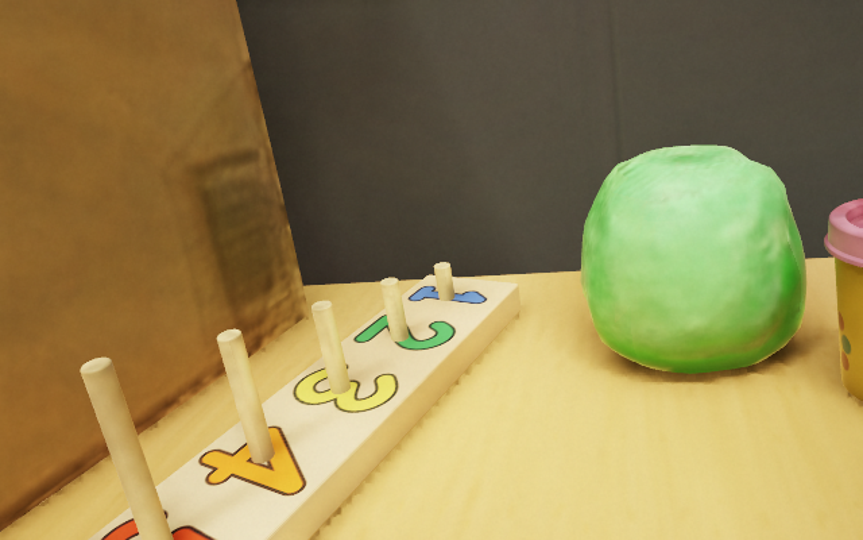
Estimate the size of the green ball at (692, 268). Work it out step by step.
Physical span ≈ 8.2 cm
Edge pixels: (681, 145), (702, 372)
Span in the image = √((702 - 681)² + (372 - 145)²) = 228 px
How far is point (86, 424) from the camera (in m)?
0.251
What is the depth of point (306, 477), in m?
0.207
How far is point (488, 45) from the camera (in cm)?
37.1
